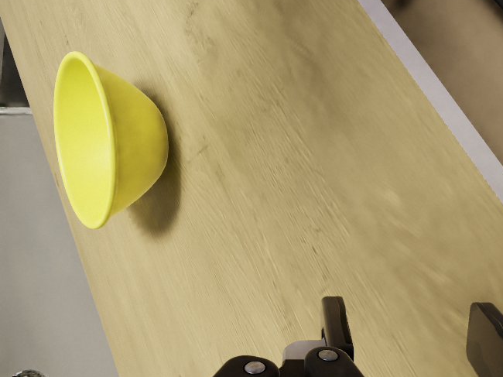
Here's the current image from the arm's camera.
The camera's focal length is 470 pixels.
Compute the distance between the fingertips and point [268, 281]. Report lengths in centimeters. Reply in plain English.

Around 22.6 centimeters, I'd say.

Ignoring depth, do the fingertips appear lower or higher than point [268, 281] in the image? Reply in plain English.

In the image, the fingertips appear lower than point [268, 281].

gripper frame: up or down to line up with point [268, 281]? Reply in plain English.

The gripper should go down.

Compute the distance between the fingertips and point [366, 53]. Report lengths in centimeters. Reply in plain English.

Around 17.1 centimeters, I'd say.

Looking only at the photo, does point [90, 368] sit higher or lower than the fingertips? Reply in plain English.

Point [90, 368] is lower in the photo.

